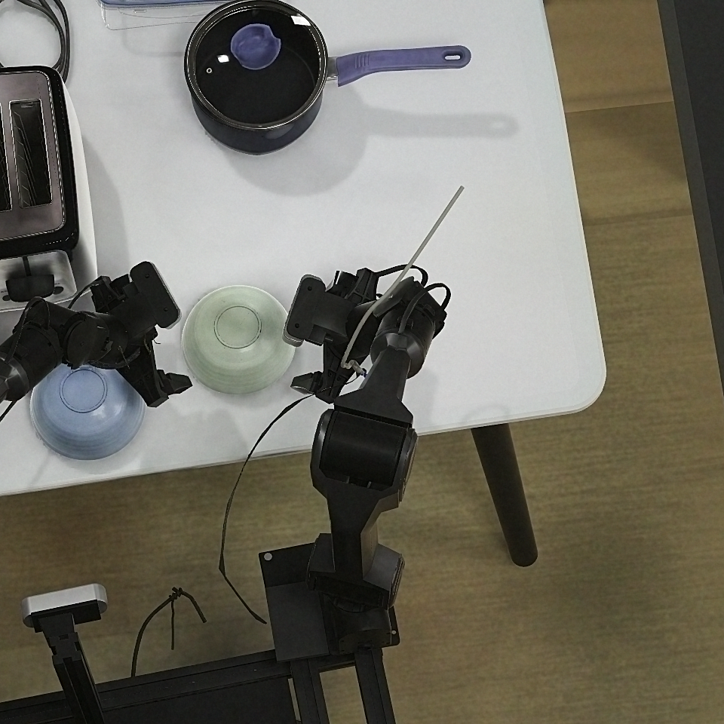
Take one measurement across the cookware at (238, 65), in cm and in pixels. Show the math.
Actual size ≈ 16.5 cm
Opposite edges: (186, 65), (328, 65)
Size in the image = 328 - 186 = 142 px
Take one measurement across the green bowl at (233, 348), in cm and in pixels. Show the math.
Actual size ≈ 12.4 cm
Opposite edges: (224, 287), (248, 393)
Size in the image = sqrt((248 - 224)^2 + (393 - 287)^2) = 109 px
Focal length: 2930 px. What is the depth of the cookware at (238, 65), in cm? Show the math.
Depth = focal length * actual size / size in the image = 2930 * 16.5 / 142 = 340.5 cm
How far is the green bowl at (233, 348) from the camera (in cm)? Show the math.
Depth = focal length * actual size / size in the image = 2930 * 12.4 / 109 = 333.3 cm
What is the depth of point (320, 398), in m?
3.224
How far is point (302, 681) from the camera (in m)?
3.272
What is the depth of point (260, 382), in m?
3.333
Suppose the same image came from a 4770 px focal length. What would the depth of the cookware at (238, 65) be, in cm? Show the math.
Depth = focal length * actual size / size in the image = 4770 * 16.5 / 142 = 554.3 cm
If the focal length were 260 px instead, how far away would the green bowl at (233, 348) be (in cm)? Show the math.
Depth = focal length * actual size / size in the image = 260 * 12.4 / 109 = 29.6 cm
